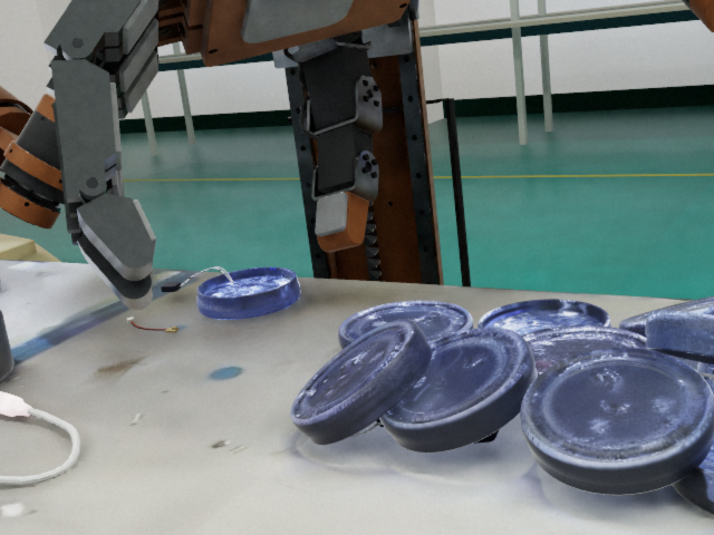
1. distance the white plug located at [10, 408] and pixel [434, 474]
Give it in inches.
8.5
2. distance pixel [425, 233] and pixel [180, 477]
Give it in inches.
25.1
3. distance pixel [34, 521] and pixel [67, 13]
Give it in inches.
8.4
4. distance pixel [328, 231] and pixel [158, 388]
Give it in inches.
5.6
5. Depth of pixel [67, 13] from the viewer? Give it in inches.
15.5
